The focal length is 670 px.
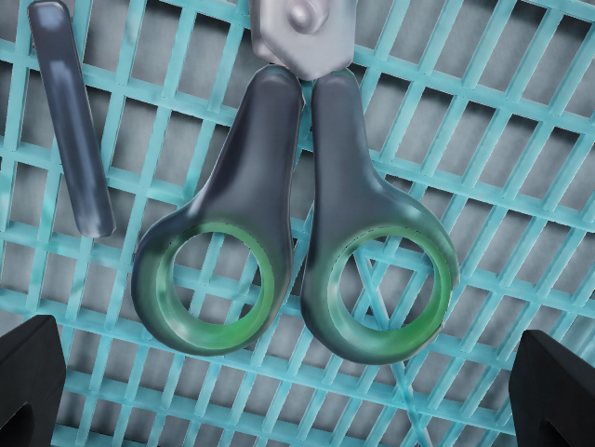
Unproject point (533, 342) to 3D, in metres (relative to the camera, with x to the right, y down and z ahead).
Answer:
(0.038, 0.019, 0.108)

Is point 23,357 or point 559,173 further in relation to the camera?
point 559,173

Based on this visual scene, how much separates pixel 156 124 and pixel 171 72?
0.034 feet

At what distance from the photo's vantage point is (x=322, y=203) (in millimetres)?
122

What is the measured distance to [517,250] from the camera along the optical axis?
134 mm

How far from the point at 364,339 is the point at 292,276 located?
20 millimetres

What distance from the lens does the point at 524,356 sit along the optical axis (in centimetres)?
11.2

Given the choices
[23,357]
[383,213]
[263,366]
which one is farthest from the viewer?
[263,366]

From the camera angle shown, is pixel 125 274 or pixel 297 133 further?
pixel 125 274

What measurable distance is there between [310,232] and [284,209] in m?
0.012

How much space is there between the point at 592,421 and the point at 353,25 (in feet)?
0.223

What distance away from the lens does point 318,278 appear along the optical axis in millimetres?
130

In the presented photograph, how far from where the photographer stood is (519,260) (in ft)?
0.441

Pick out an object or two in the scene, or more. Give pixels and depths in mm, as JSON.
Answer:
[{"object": "scissors", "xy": [247, 182], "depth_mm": 119}, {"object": "light blue plastic basket", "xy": [499, 419], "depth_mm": 156}]

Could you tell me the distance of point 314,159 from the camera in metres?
0.119

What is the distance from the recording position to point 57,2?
0.358 ft

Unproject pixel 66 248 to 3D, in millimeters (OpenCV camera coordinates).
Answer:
(-46, 5, 134)

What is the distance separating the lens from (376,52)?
0.376ft
